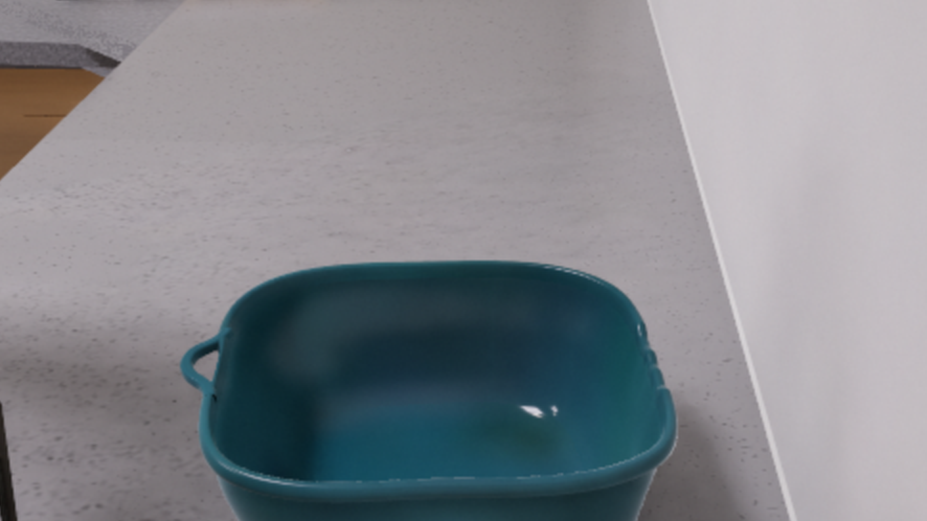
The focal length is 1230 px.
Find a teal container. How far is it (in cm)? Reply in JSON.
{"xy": [460, 407], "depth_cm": 67.9}
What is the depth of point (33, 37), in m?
1.36
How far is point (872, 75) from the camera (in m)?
0.48
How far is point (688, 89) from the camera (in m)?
1.06
